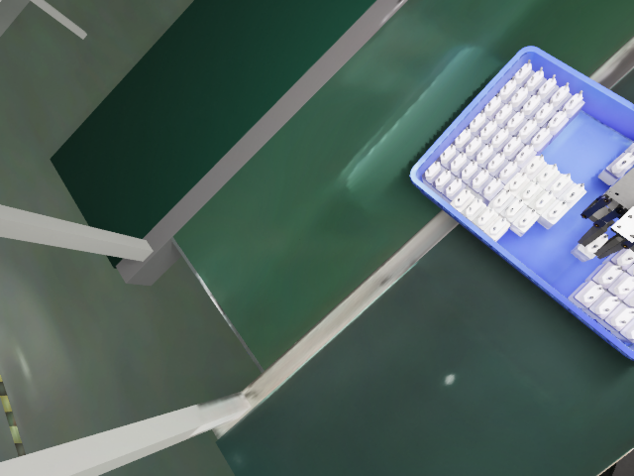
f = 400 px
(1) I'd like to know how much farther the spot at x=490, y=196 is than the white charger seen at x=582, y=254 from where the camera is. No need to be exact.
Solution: 4 inches
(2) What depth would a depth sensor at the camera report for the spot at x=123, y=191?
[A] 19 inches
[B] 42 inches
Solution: [B] 42 inches
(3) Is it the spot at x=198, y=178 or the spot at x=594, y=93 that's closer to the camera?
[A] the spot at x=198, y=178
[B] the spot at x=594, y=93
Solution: [B] the spot at x=594, y=93
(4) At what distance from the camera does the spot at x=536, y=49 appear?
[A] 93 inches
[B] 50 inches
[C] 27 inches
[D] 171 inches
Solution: [C] 27 inches
